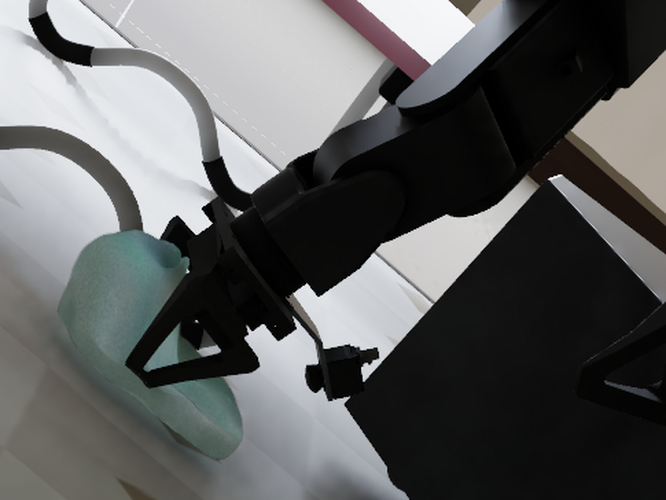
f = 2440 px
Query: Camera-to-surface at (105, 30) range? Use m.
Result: 2.31
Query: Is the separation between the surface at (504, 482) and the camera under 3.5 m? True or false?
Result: True
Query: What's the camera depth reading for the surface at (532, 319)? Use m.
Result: 1.58
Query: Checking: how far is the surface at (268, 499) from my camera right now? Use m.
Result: 1.49
